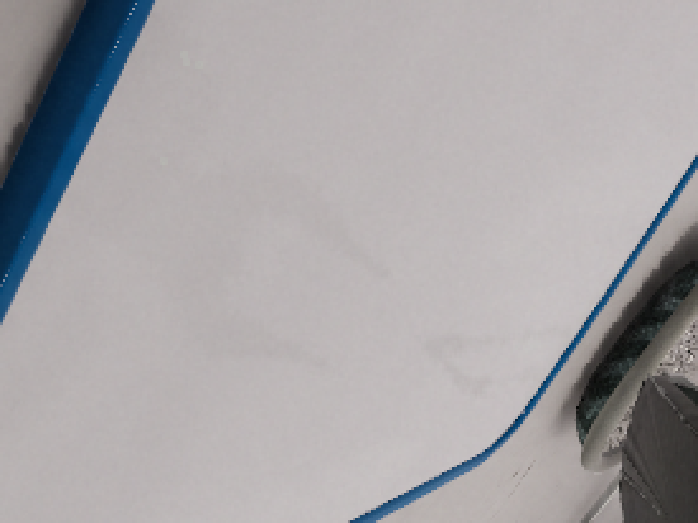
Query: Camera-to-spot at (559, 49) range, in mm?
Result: 284 mm
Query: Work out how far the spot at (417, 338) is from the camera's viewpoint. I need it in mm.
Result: 321 mm
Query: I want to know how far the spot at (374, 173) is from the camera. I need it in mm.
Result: 246 mm
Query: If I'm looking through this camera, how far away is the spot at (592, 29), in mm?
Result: 292 mm
